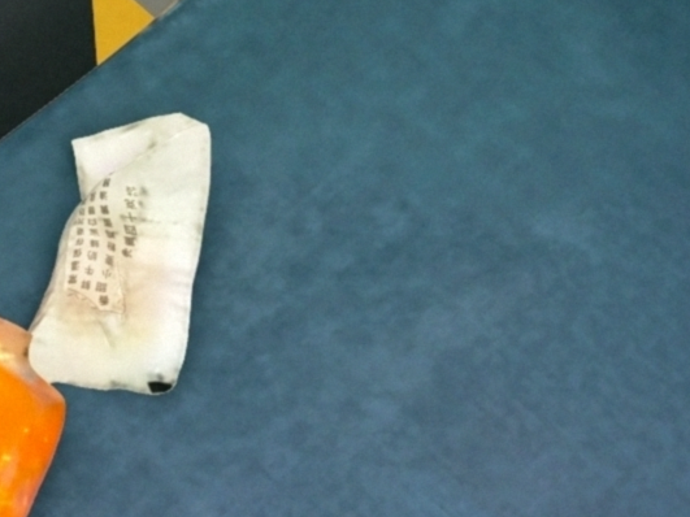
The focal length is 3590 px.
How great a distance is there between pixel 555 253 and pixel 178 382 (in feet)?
0.552

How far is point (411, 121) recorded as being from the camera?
153.2 centimetres

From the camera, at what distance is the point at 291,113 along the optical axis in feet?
5.030

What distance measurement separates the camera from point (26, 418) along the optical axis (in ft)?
4.657

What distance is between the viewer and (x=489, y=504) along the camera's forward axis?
1446 mm

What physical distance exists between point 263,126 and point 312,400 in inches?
5.21

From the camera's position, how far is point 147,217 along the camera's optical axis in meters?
1.474

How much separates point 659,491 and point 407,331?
0.407 ft

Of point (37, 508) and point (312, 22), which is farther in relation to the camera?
point (312, 22)

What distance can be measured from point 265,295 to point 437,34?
0.487 ft

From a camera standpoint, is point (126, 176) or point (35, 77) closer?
point (126, 176)

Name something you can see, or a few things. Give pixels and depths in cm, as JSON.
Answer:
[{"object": "white packet", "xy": [152, 200], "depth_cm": 147.4}]

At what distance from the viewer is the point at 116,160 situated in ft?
4.928

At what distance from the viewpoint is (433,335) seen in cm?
148.3

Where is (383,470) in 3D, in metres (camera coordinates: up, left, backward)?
(-0.086, -0.016, -1.452)

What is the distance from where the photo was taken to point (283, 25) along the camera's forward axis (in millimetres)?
1555

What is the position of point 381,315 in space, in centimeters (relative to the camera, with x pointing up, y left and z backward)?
(-2.3, -1.5, -148.7)
